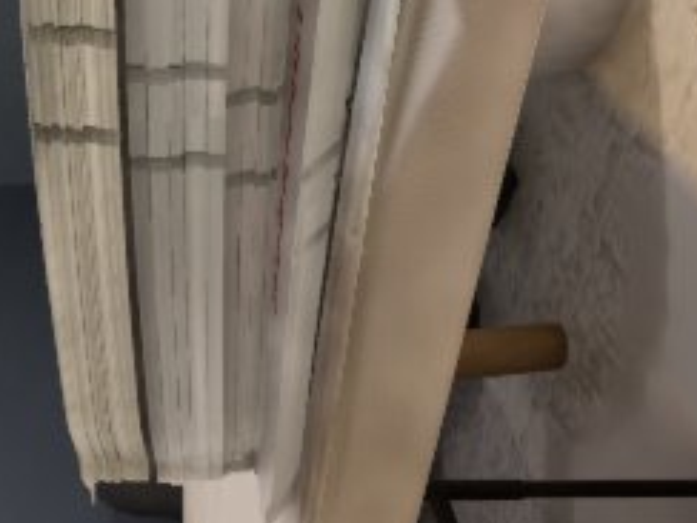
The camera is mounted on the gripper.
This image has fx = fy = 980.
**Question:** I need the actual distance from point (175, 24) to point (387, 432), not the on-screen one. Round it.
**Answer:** approximately 0.18 metres

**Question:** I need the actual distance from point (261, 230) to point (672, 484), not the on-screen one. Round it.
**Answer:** approximately 1.07 metres

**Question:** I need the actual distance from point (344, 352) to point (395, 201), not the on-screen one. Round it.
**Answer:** approximately 0.07 metres

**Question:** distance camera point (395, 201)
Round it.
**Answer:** approximately 0.33 metres

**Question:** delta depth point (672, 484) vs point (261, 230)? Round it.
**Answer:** approximately 0.93 metres

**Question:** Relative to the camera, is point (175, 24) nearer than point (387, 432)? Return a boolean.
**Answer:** true

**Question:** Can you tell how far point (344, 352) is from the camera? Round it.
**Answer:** approximately 0.37 metres

